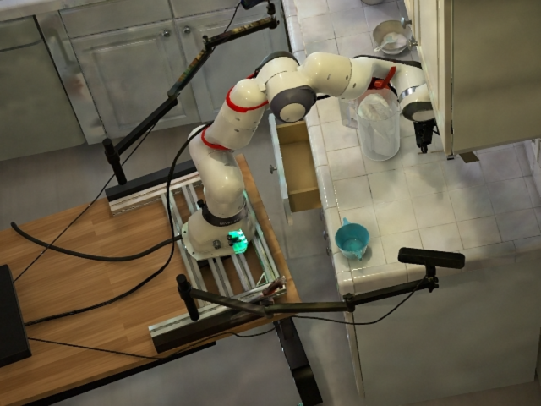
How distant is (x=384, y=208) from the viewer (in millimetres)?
3527

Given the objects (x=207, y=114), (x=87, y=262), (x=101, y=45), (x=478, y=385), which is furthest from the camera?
(x=207, y=114)

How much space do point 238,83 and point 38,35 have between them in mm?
1386

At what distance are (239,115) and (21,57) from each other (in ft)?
4.894

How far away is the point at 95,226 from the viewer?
377.2cm

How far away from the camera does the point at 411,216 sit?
350.1 centimetres

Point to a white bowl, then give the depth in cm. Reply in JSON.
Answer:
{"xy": [394, 27], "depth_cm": 386.5}

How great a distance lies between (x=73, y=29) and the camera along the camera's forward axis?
14.163 ft

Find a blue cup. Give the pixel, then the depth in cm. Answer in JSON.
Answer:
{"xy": [356, 242], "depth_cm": 347.2}

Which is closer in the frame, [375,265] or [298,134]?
[375,265]

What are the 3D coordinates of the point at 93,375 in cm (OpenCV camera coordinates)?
(-51.2, 50.0, 347.6)

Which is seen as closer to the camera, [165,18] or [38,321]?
[38,321]

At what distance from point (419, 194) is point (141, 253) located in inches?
33.56

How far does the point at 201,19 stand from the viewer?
14.337ft

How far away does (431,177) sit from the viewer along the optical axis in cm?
356.8

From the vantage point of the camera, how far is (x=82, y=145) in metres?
5.000

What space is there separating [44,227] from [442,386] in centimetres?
144.2

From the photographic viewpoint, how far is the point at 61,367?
137.98 inches

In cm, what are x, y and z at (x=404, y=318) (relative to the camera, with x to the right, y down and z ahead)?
(40.9, 35.2, 367.0)
